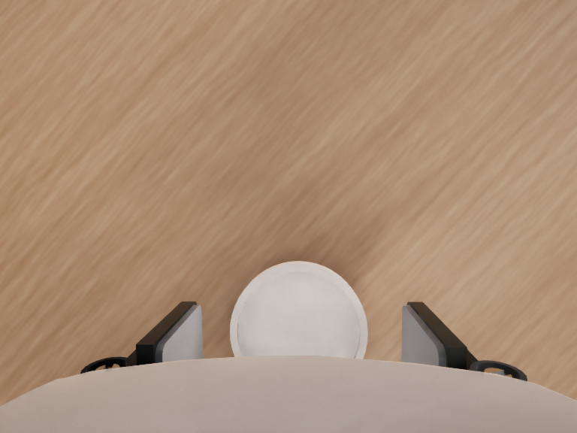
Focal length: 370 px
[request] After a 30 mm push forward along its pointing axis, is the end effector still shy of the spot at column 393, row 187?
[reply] yep
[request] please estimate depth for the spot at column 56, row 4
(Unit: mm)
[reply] 205 mm
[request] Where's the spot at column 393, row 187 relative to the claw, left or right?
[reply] right
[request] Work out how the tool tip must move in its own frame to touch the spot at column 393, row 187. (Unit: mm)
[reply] 48 mm to the right / 58 mm up / 59 mm forward
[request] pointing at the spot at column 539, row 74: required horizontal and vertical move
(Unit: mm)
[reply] 125 mm to the right / 117 mm up
